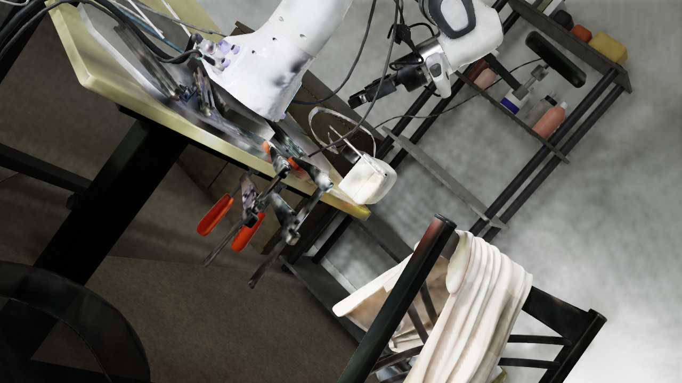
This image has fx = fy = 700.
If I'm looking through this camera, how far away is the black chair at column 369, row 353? 0.94 metres.
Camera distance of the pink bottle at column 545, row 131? 2.65 metres.
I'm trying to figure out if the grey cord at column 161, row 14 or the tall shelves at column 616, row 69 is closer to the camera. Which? The grey cord.
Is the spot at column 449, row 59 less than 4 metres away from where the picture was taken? Yes.
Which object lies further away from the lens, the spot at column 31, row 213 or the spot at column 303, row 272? The spot at column 303, row 272.
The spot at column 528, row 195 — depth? 2.84 metres.
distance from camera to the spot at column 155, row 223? 2.58 metres.
